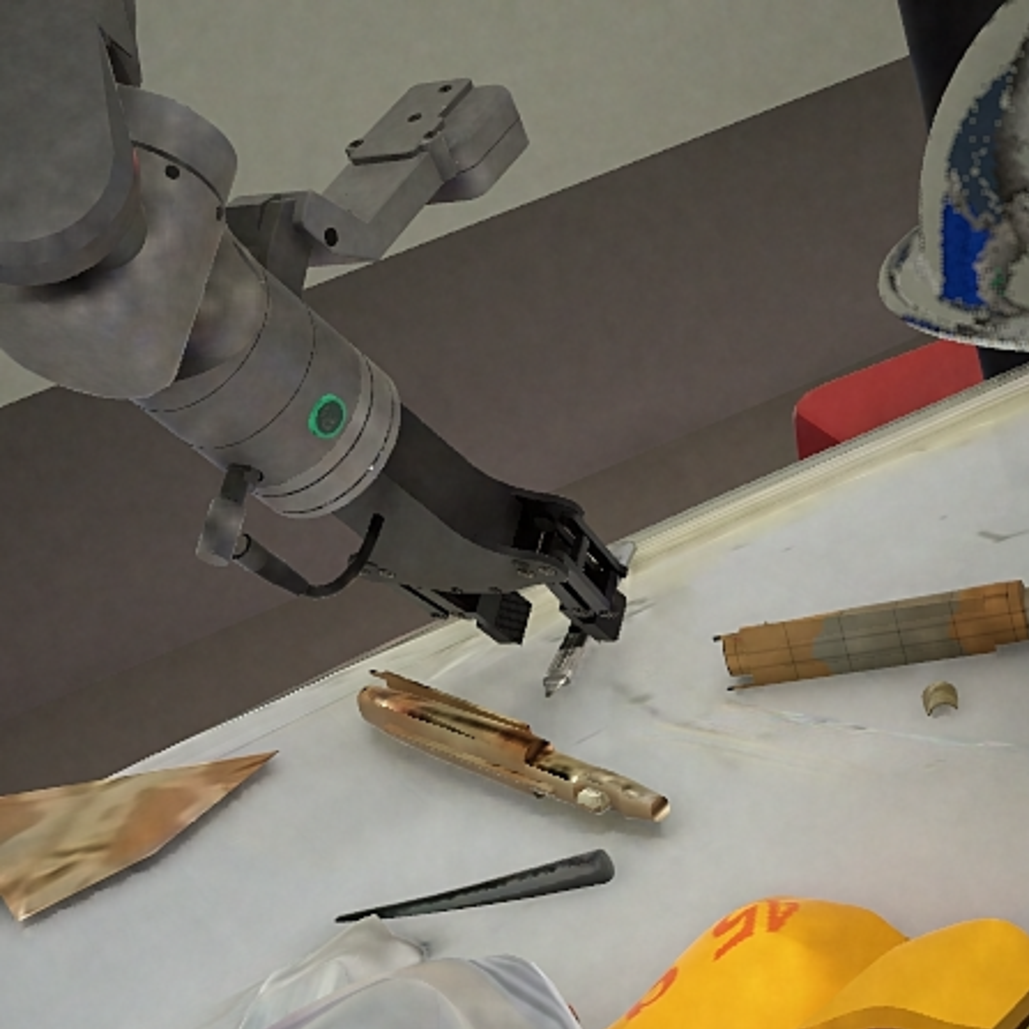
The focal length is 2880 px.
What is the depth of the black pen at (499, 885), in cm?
94.3
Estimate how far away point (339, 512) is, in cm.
96.2
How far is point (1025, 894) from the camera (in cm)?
82.0
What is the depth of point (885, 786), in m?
0.900
